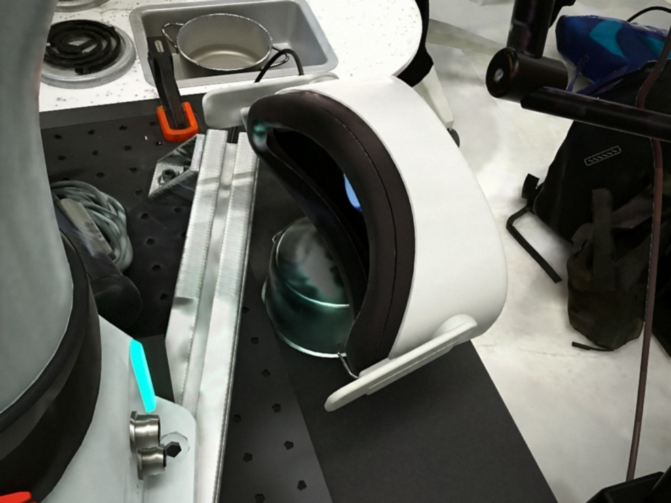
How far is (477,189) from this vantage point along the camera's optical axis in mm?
356

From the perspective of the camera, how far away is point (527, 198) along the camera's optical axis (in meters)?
1.556

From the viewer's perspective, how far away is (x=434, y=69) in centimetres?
166.1

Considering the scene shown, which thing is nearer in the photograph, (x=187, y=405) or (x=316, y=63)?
(x=187, y=405)

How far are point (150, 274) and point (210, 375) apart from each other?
0.117 meters

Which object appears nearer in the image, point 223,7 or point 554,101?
point 554,101

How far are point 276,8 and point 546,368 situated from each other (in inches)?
32.69

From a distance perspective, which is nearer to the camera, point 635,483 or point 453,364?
point 635,483

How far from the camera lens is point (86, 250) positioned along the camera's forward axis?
40.8 cm

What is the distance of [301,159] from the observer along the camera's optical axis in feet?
1.478

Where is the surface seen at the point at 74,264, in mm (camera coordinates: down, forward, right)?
(5, 245, -95)

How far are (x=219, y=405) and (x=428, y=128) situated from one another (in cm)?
19.1

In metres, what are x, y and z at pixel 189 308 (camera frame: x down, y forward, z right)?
(0.034, 0.407, -0.089)

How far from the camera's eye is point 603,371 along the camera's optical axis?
4.329ft

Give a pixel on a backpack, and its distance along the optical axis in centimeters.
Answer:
(615, 296), 132.8 centimeters

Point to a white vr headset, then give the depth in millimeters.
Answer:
(362, 178), 349 millimeters

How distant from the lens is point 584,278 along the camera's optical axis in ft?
4.413

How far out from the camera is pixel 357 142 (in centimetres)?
35.8

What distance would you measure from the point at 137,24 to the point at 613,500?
80.8cm
